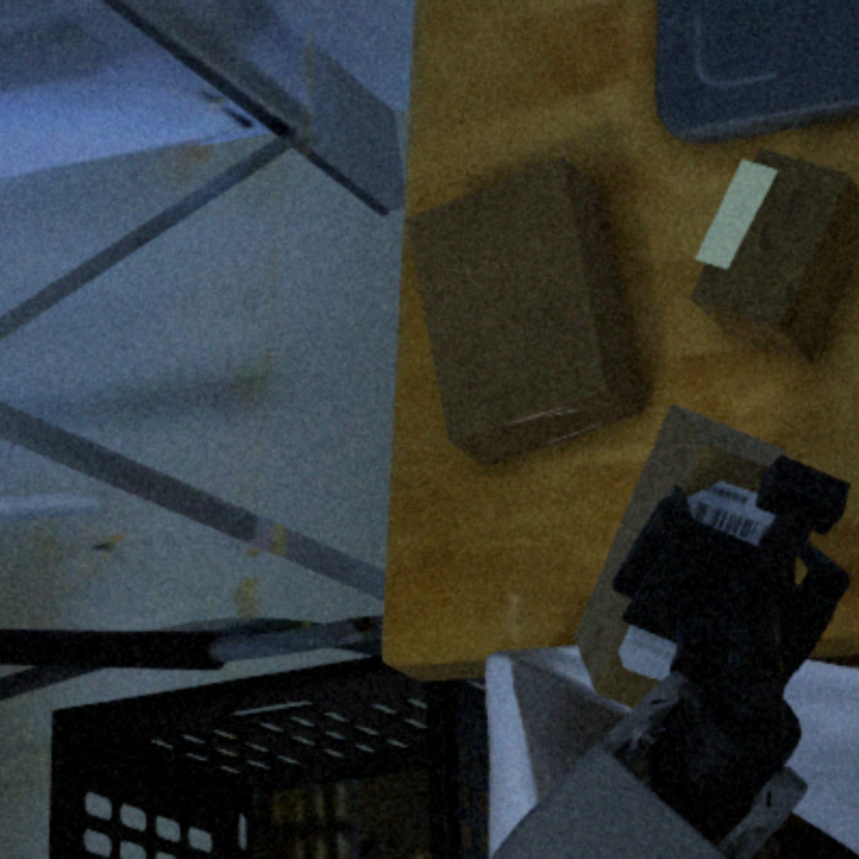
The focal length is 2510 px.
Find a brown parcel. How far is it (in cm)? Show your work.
Position in the image: (492, 260)
Edge pixels: (496, 182), (551, 445)
Apparent span = sqrt((551 - 496)**2 + (445 - 182)**2) = 269 px
Real span ~ 20.0 cm
Distance = focal length * real span / apparent span = 2510 * 20.0 / 269 = 186.6 cm
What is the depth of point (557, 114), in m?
1.922
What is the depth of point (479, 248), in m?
1.843
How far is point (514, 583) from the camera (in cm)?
181.6
